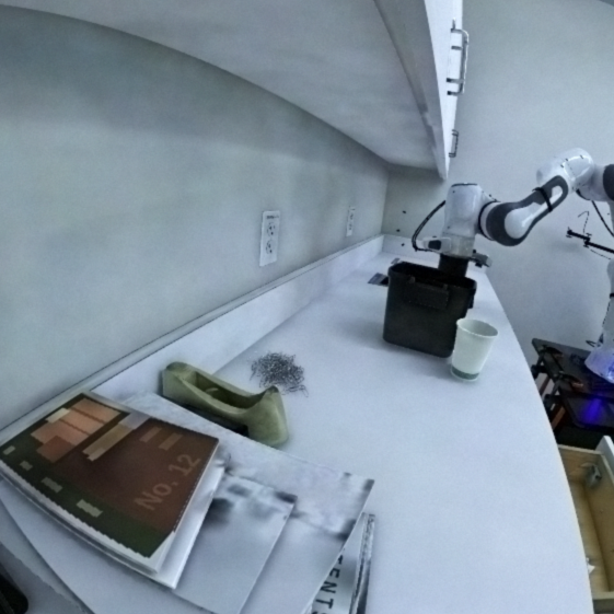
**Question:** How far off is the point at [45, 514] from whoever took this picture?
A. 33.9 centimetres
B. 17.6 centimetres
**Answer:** B. 17.6 centimetres

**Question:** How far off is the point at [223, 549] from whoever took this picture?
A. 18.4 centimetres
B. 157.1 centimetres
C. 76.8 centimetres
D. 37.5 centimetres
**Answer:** A. 18.4 centimetres

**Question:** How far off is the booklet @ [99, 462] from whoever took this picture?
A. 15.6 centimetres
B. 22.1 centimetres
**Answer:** B. 22.1 centimetres

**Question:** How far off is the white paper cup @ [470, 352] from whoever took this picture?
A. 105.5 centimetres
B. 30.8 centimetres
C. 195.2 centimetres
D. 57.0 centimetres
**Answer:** D. 57.0 centimetres

